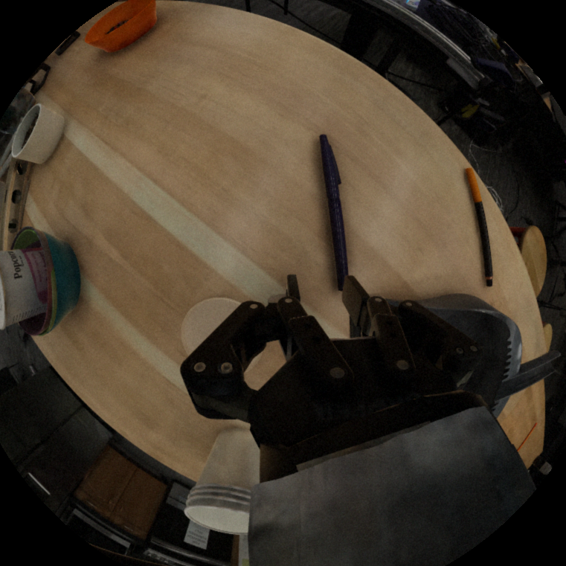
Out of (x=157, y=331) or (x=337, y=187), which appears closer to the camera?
(x=337, y=187)

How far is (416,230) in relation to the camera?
0.19 m

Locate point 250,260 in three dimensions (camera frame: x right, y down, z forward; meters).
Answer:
(-0.028, -0.019, 0.191)

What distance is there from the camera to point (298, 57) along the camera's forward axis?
15.8 cm

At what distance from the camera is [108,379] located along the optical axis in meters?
0.21

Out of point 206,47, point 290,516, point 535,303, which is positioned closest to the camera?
point 290,516

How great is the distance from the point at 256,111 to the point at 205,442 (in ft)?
1.22

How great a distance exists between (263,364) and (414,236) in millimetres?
193

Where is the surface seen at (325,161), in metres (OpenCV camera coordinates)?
(0.036, -0.103, 0.169)

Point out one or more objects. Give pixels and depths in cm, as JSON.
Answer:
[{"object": "dark marker", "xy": [337, 236], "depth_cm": 17.9}, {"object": "purple bowl", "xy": [40, 324], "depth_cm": 14.9}]

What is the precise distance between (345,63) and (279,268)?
24.7 cm

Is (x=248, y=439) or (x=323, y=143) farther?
(x=248, y=439)

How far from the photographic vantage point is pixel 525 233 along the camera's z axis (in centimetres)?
52.2

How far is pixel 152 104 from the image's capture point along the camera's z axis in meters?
0.16

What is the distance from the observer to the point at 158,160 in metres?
0.17

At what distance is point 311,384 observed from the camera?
2.81 inches

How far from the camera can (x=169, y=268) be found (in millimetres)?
190

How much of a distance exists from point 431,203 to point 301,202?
0.14 m
